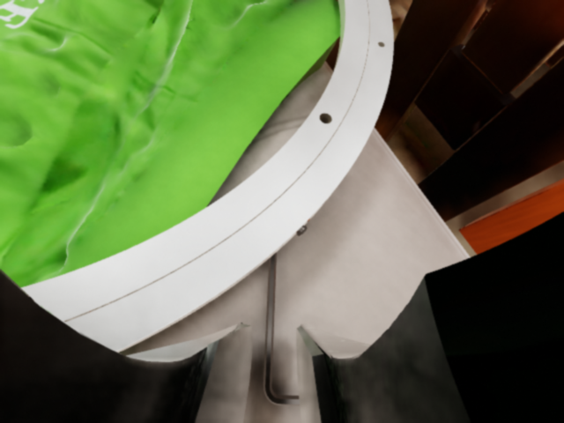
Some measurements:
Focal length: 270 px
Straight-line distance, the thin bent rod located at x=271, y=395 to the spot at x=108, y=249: 9cm.
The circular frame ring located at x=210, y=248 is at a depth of 9cm.
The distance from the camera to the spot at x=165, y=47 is 18cm.
